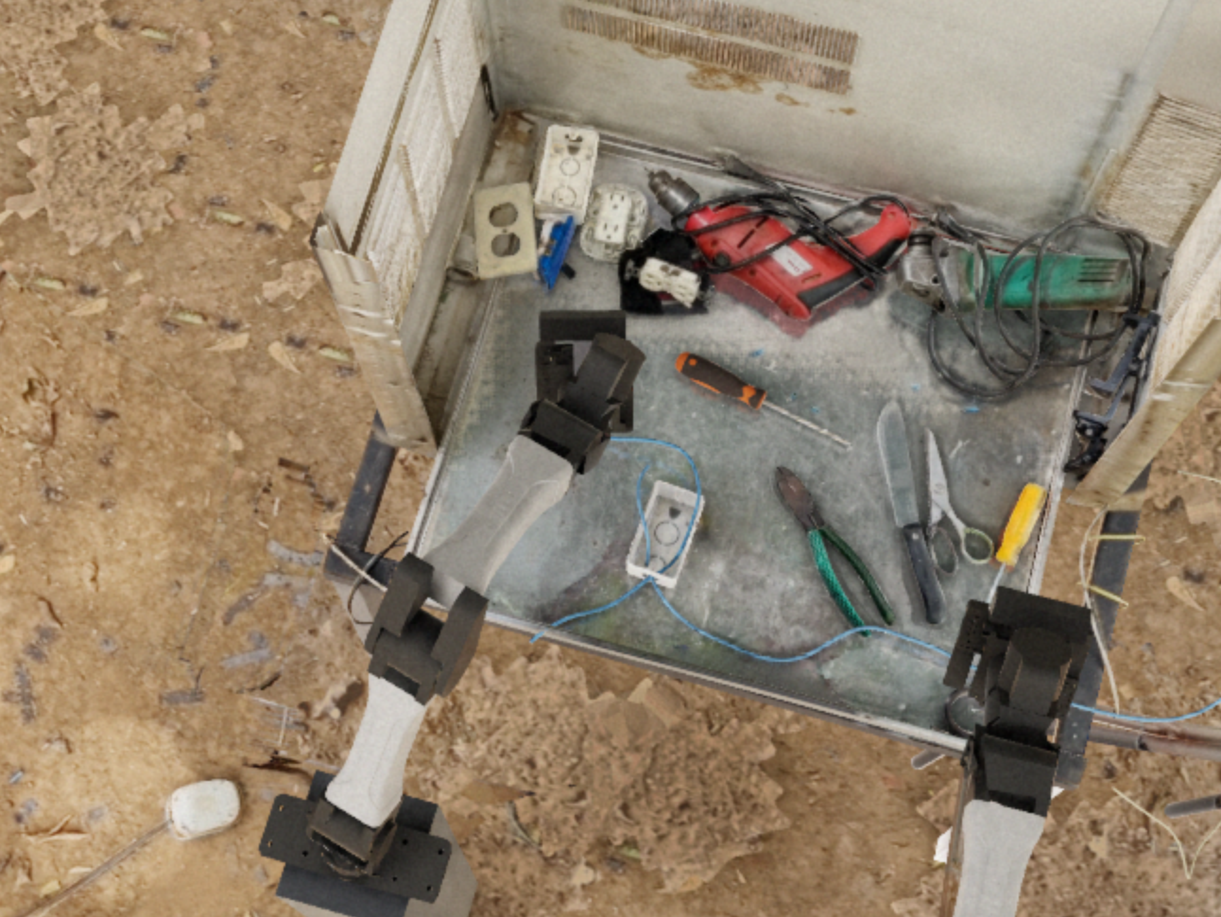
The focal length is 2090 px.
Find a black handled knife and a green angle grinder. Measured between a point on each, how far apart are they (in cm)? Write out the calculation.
Black handled knife: at (885, 426), depth ≈ 242.2 cm
Green angle grinder: at (1048, 282), depth ≈ 239.6 cm
Difference across the image ≈ 24.6 cm
Depth difference = 242.2 - 239.6 = 2.6 cm
Straight-line distance = sqrt(difference across the image^2 + depth difference^2) = sqrt(24.6^2 + 2.6^2) = 24.7 cm
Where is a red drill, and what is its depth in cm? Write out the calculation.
Position in the image: (798, 280)
Opposite edges: (665, 210), (886, 269)
Apparent size = sqrt((886 - 665)^2 + (269 - 210)^2) = 229 px
Actual size ≈ 26.8 cm
Distance from the camera = focal length * actual size / apparent size = 2090 * 26.8 / 229 = 244.6 cm
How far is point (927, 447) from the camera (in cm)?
241.8
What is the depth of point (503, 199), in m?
2.48
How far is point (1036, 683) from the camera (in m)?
1.87
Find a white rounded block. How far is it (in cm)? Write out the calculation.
Position in the image: (222, 810)
Opposite edges: (172, 814), (243, 800)
Apparent size = sqrt((243 - 172)^2 + (814 - 800)^2) = 72 px
Actual size ≈ 10.5 cm
Distance from the camera = focal length * actual size / apparent size = 2090 * 10.5 / 72 = 304.8 cm
